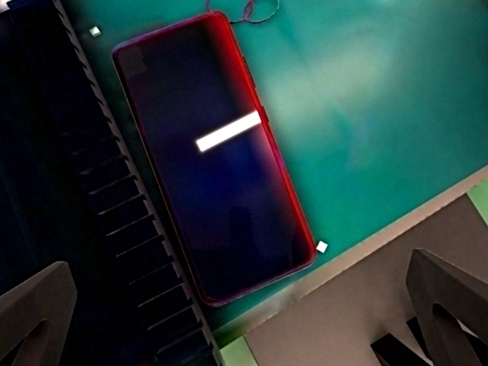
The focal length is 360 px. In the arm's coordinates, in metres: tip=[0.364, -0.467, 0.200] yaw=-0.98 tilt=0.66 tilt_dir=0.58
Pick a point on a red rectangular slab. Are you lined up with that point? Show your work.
Red rectangular slab: pixel (180, 88)
Spot straight below the gripper: (241, 243)
Error right in the image: about -0.036 m
Error up in the image: about 0.096 m
Image right, in the arm's axes = (cos(yaw), sin(yaw)) = (cos(-0.98), sin(-0.98)) = (0.557, -0.830)
Image up, in the arm's axes = (-sin(yaw), cos(yaw)) = (0.830, 0.557)
Move = error right * image right + error up * image up = -0.036 * (0.557, -0.830) + 0.096 * (0.830, 0.557) = (0.060, 0.083) m
Target = tip + move = (0.364, -0.467) + (0.060, 0.083) = (0.424, -0.384) m
Length of the move = sqrt(0.060^2 + 0.083^2) = 0.102 m
Lined up (within 0.02 m)? 0.102 >= 0.02, so no
